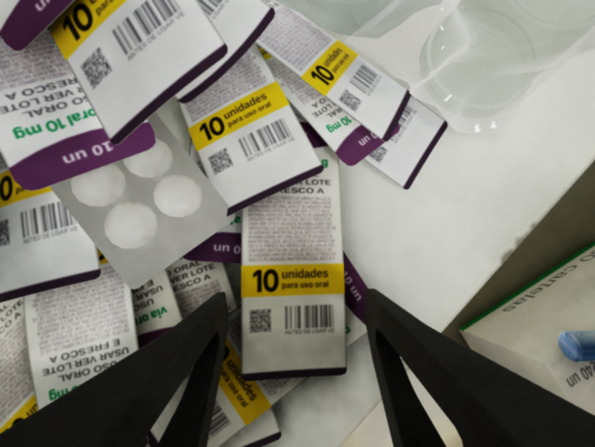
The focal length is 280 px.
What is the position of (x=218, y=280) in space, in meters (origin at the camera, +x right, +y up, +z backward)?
(-0.034, -0.025, -0.123)

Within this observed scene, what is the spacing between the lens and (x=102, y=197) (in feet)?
0.29

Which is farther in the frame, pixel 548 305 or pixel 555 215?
pixel 555 215

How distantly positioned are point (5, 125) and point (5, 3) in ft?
0.11

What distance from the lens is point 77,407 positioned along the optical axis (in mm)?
49

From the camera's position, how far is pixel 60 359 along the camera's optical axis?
0.342 feet

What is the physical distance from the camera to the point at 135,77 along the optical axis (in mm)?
76

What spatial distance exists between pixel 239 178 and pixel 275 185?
1.4 centimetres

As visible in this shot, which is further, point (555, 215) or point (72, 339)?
point (555, 215)

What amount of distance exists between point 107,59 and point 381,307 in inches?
4.28

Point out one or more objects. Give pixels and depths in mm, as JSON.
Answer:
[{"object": "loose blister pack", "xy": [163, 225], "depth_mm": 95}]

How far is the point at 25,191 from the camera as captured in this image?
0.10m

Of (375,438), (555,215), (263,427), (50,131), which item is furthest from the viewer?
(555,215)

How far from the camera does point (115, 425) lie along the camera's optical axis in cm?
4.5

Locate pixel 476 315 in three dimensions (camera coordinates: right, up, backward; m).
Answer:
(0.169, -0.087, -0.268)

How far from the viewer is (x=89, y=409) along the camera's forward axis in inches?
1.90

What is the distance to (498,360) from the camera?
0.23 meters

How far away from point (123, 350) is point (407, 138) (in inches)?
5.83
